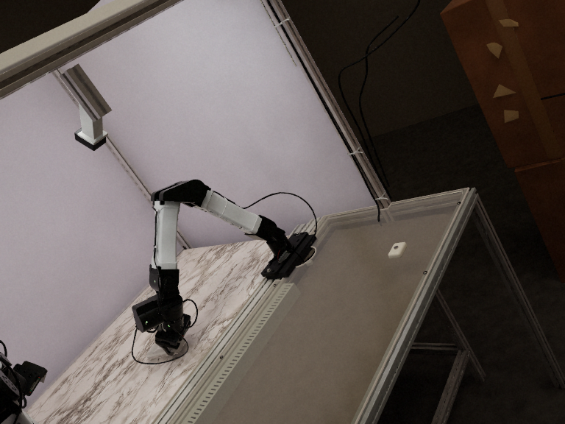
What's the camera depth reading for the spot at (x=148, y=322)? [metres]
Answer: 1.33 m
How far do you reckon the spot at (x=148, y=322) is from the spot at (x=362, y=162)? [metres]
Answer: 0.73 m
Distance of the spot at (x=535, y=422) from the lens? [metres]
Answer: 1.58 m
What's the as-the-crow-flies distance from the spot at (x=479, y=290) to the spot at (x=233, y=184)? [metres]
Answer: 1.15 m
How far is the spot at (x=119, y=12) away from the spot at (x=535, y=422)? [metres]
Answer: 1.61 m
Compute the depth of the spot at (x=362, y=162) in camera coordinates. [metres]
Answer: 1.48 m
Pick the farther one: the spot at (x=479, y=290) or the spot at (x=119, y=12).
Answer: the spot at (x=479, y=290)
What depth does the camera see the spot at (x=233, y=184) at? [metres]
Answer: 1.89 m
